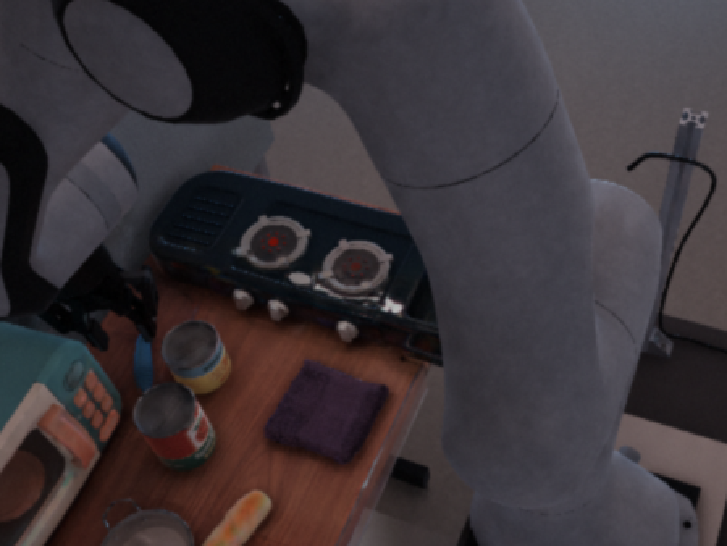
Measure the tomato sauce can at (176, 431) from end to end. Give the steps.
Physical span ≈ 10.0 cm
Edges: (152, 387), (196, 467)
Span in the image = √((196 - 152)² + (467 - 387)²) = 91 px
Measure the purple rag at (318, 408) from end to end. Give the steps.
Physical span ≈ 10.7 cm
Edges: (284, 396), (371, 428)
Span in the image = √((371 - 284)² + (428 - 396)²) = 93 px
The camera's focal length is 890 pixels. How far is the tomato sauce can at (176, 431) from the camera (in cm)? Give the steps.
Distance = focal length × physical span / span in the image = 890 × 10.0 / 91 = 97.8 cm
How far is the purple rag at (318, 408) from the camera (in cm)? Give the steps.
Distance = focal length × physical span / span in the image = 890 × 10.7 / 93 = 102.4 cm
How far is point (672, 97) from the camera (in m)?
2.273
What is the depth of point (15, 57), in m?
0.539
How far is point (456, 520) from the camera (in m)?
1.680
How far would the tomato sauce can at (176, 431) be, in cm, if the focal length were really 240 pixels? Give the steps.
Distance = focal length × physical span / span in the image = 240 × 10.0 / 91 = 26.4 cm
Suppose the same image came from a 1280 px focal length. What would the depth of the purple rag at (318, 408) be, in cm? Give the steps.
Distance = focal length × physical span / span in the image = 1280 × 10.7 / 93 = 147.3 cm
